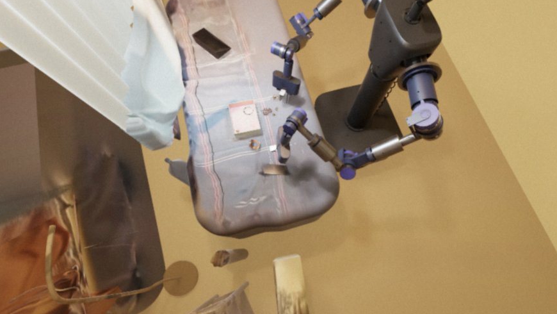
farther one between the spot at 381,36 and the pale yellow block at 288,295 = The pale yellow block at 288,295
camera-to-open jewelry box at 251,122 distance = 1.56m
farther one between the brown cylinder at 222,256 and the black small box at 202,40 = The black small box
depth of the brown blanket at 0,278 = 1.34m
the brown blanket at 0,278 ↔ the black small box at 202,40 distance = 1.58m
